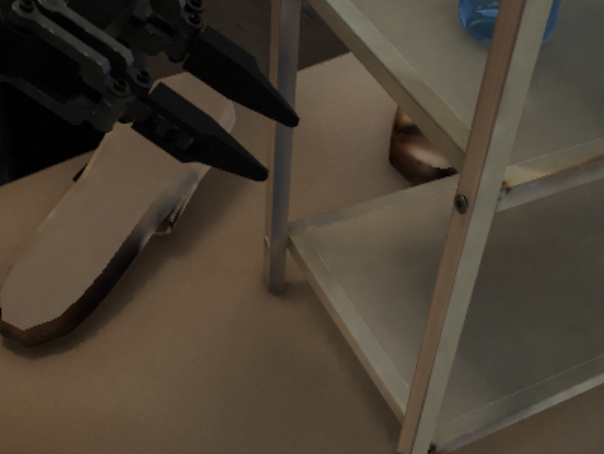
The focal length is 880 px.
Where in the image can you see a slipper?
(130, 213)

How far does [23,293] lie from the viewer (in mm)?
772

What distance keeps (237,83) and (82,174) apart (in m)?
0.463

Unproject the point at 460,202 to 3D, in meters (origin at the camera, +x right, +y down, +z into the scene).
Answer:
(0.083, -0.013, 0.460)

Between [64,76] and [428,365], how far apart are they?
0.962 ft

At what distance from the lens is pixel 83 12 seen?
1.226ft

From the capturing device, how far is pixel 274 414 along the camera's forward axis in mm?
733

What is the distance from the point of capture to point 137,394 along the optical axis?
74.3 cm

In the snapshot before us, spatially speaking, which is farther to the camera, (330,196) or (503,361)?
(330,196)

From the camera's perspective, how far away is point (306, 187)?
93.3cm

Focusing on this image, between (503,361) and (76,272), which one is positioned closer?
(503,361)

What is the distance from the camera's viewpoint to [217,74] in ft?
1.363

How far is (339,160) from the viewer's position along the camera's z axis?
38.11 inches

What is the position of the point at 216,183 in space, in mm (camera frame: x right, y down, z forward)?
(-90, -46, 932)

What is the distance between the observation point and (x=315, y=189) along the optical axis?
36.71 inches

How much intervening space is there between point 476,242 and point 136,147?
0.463 m

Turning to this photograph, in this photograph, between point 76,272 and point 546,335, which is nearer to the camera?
point 546,335

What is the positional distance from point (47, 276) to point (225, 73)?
0.426m
